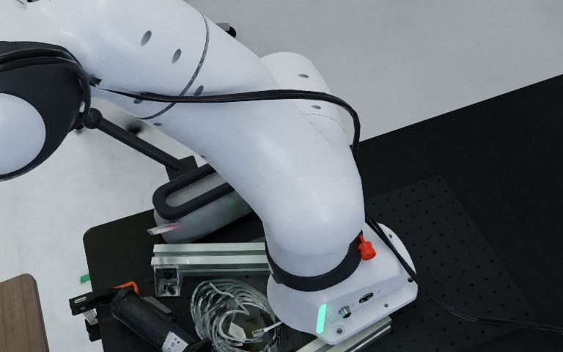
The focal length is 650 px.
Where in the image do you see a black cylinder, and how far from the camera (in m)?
[162,325], 0.962 m

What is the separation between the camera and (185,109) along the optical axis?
553mm

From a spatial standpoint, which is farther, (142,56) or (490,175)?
(490,175)

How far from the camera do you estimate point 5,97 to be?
429mm

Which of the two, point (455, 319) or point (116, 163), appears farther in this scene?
point (116, 163)

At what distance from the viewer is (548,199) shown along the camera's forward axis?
1.12 m

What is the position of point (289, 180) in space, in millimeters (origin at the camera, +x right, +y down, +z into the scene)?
(8, 4, 611)

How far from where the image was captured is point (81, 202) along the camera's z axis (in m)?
2.10

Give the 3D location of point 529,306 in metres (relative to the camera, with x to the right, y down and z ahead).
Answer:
(0.379, 0.200, 0.991)

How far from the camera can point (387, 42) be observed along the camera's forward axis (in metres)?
2.41

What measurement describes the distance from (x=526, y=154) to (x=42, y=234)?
4.873 ft

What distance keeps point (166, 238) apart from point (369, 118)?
125.1 centimetres

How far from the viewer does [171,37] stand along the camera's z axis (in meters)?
0.52

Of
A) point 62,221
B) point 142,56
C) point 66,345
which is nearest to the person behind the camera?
point 142,56

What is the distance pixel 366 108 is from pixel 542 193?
1135 mm

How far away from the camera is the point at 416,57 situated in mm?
2348

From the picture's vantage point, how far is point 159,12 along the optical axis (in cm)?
51.4

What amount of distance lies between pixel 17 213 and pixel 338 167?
1.72m
